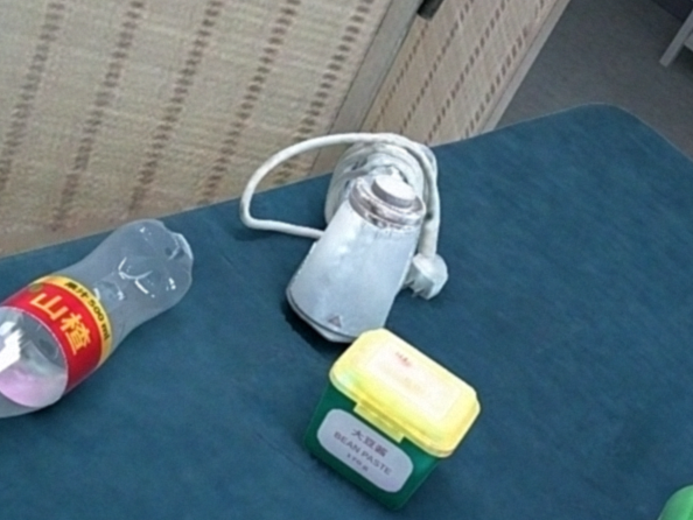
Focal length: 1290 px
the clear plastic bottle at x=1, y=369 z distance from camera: 68.1 centimeters
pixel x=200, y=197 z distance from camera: 126.3 centimeters
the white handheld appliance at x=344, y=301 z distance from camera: 88.3 centimeters
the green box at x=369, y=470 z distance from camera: 79.4 centimeters
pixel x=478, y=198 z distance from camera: 117.5 centimeters
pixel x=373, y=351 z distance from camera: 79.5 centimeters
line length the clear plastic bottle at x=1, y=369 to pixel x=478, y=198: 59.0 centimeters
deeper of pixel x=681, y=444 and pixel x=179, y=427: Pixel x=681, y=444
